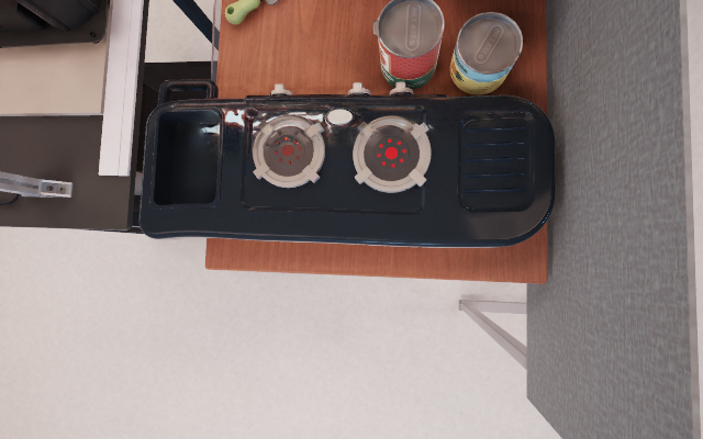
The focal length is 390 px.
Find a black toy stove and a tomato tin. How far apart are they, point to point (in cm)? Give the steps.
Black toy stove: pixel (453, 148), depth: about 40.9 cm
Tomato tin: pixel (406, 37), depth: about 39.5 cm
Offset in the image plane: about 11.9 cm
Depth offset = 40.9 - 39.5 = 1.4 cm
Distance = sqrt(offset in the image plane^2 + depth offset^2) = sqrt(11.9^2 + 1.4^2) = 12.0 cm
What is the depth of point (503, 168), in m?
0.405
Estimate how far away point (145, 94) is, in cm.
73.8
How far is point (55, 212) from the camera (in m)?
0.516
